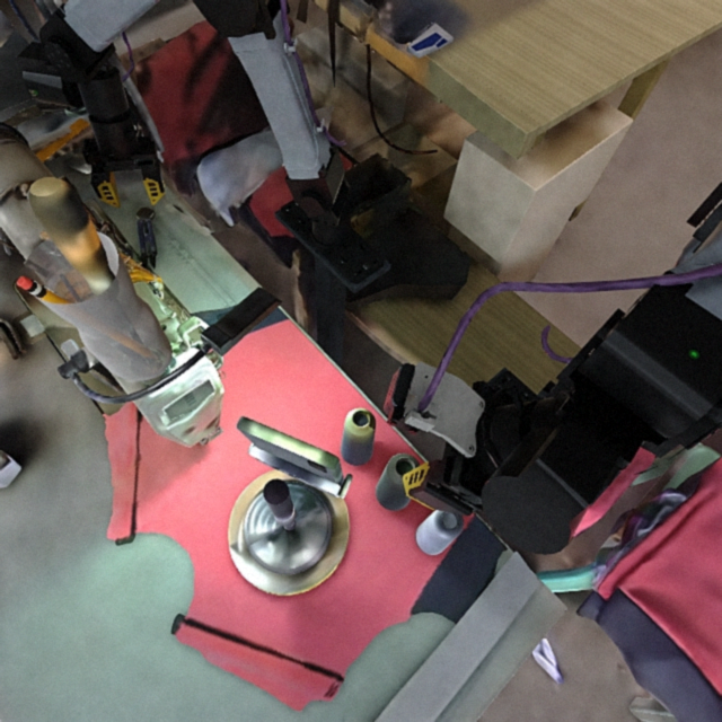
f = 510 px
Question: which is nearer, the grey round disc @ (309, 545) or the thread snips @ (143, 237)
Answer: grey round disc

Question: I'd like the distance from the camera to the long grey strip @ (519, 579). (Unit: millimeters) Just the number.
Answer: 617

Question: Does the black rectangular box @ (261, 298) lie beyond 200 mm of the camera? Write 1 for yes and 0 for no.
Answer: 1

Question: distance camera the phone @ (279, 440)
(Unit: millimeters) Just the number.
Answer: 370

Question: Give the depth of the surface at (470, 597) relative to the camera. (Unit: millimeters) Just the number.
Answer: 604

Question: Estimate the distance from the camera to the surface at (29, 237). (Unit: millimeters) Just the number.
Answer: 557

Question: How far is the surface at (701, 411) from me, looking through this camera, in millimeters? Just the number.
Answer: 284

